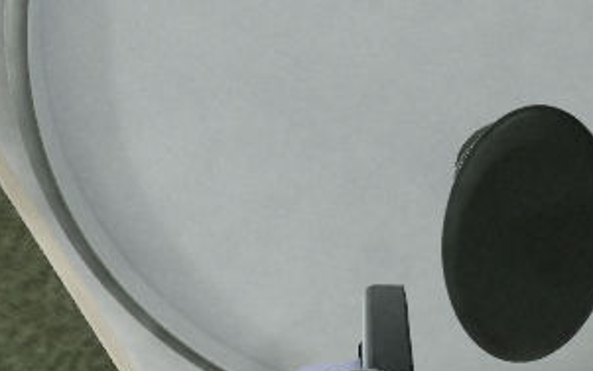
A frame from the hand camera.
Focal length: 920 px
<question>Depth to pixel x=34, y=115, please. Give it in cm. Format: JSON</question>
<answer>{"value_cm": 23.2}</answer>
<question>Compute the depth of pixel x=400, y=298 in camera coordinates. Give it in cm. Format: JSON</question>
<answer>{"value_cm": 15.4}</answer>
<question>Could you estimate how far pixel x=24, y=289 is from the camera in cm? Format: JSON</question>
<answer>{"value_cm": 88.4}</answer>
<question>For this image, is the camera closer to pixel x=20, y=223 or not, when compared with pixel x=544, y=133? Format: JSON</question>
<answer>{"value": false}</answer>
